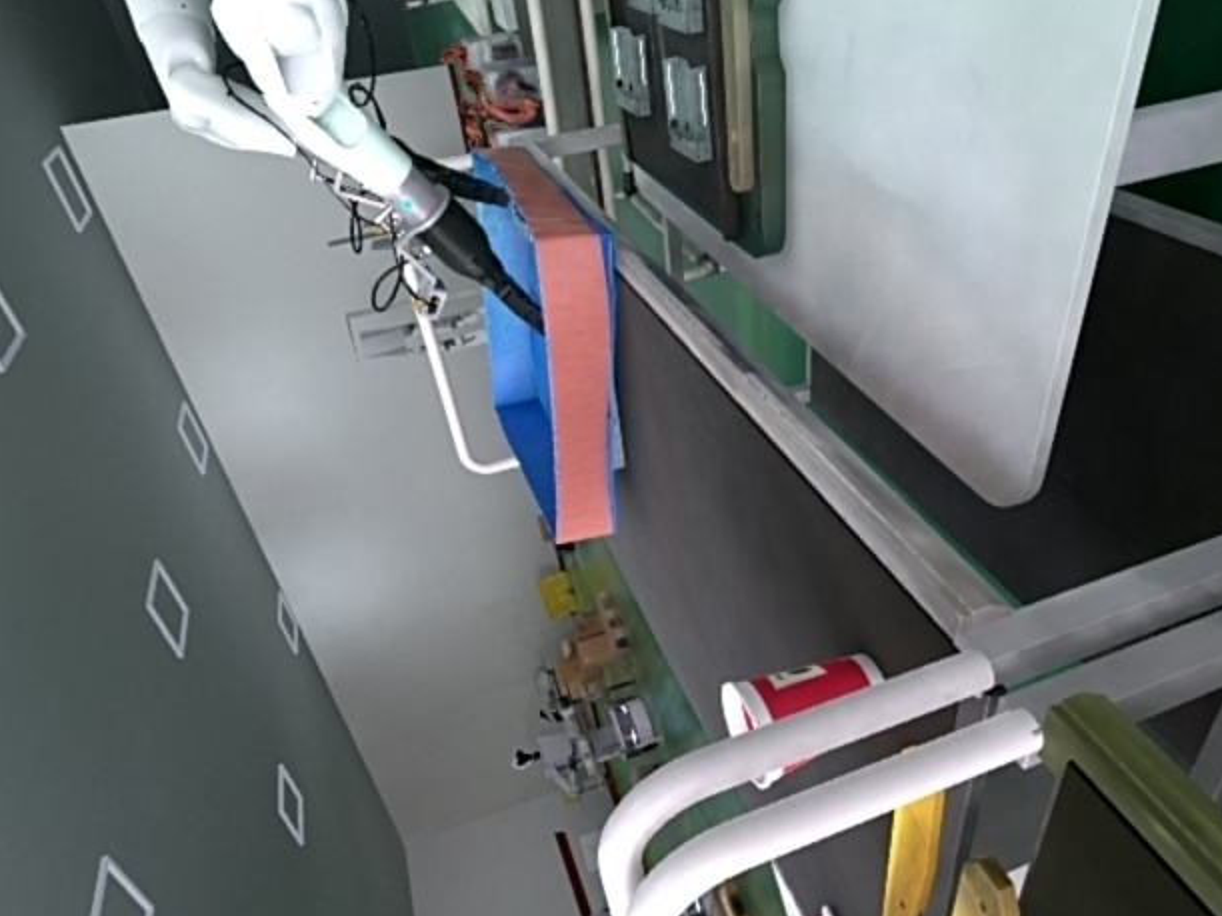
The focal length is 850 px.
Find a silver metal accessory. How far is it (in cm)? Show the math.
Location: (639, 101)
Endpoints: (626, 28), (633, 113)
Size in the image = √((633 - 626)² + (113 - 28)²) = 85 px
Real size ≈ 13.8 cm
Distance = focal length · real size / size in the image = 850 · 13.8 / 85 = 138.0 cm
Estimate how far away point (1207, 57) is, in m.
1.296
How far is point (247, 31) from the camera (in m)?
0.751
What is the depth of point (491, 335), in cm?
163.5
